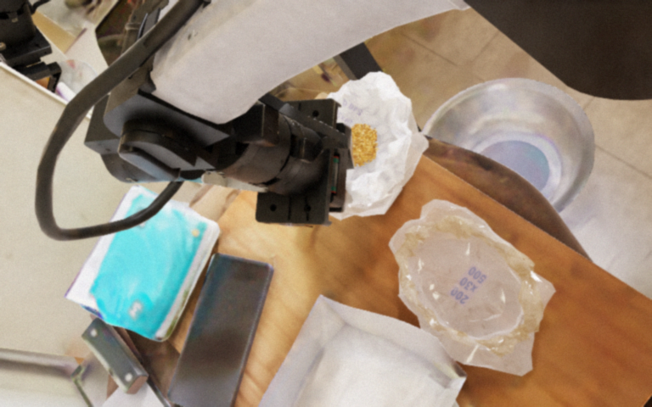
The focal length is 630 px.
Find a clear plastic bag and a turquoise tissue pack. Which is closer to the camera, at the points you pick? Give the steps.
Clear plastic bag: pixel (475, 321), depth ~ 54.2 cm
Turquoise tissue pack: pixel (180, 241), depth ~ 64.8 cm
Compare the depths: 54.2 < 64.8
Closer to the camera: clear plastic bag
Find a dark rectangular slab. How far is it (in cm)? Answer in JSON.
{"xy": [199, 380], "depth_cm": 63.0}
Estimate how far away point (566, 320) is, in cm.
51.4
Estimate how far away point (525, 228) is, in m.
0.554
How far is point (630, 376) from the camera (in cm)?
48.1
